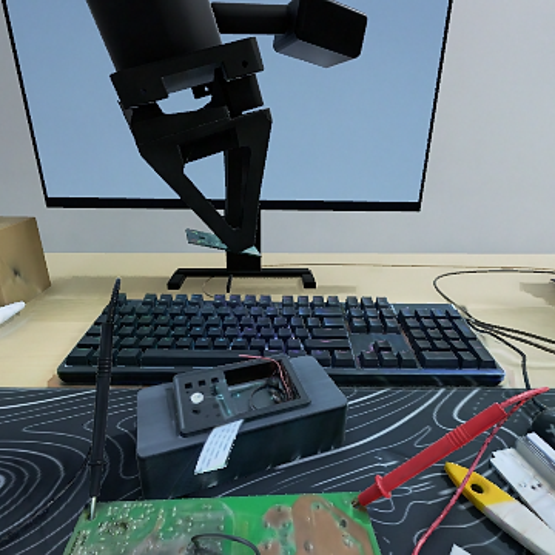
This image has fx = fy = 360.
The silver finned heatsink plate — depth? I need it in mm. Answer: Somewhere near 241 mm.
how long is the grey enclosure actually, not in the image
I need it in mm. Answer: Looks like 149 mm.
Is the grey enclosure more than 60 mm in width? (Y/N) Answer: Y.
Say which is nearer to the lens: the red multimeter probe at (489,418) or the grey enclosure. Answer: It's the red multimeter probe.
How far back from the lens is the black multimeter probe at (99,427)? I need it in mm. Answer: The black multimeter probe at (99,427) sits about 184 mm away.
